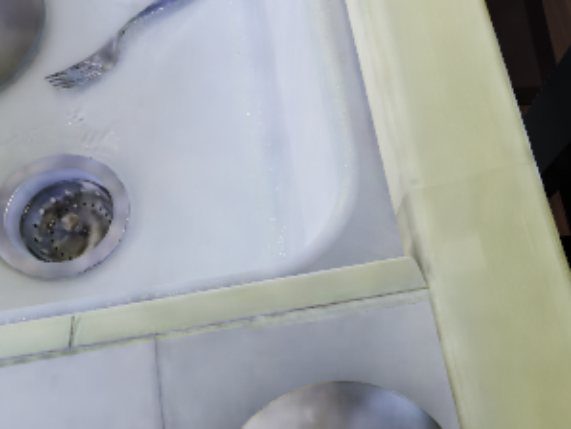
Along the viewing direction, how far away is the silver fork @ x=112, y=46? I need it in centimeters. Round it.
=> 47 centimeters
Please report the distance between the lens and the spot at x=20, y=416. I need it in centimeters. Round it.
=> 16 centimeters
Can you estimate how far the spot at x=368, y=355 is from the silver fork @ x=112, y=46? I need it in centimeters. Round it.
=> 41 centimeters
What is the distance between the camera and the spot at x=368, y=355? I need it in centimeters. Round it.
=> 16 centimeters
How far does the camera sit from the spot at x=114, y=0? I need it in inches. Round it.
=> 20 inches
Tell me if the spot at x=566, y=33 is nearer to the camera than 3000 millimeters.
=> yep
